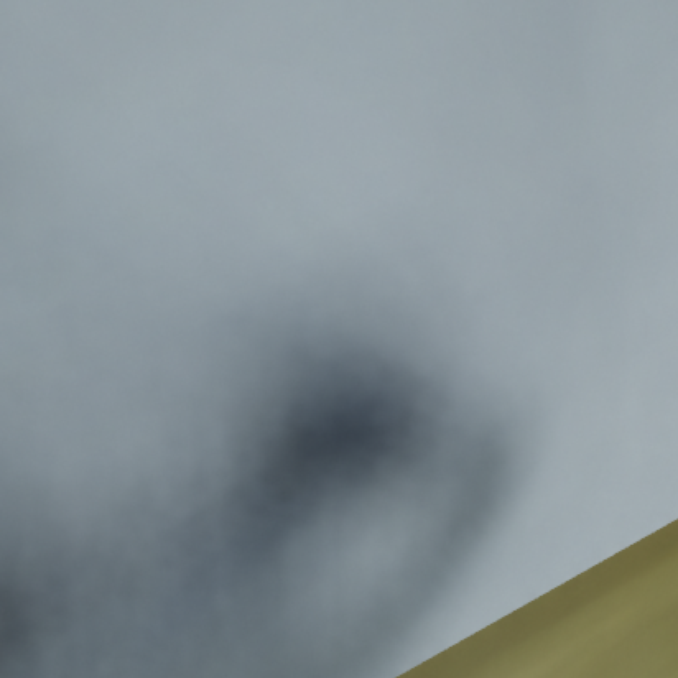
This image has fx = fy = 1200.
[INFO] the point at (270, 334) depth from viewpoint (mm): 101
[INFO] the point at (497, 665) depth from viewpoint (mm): 186
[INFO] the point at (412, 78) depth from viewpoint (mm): 97
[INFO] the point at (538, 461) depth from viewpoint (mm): 140
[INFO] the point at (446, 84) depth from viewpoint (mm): 100
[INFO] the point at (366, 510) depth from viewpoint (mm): 122
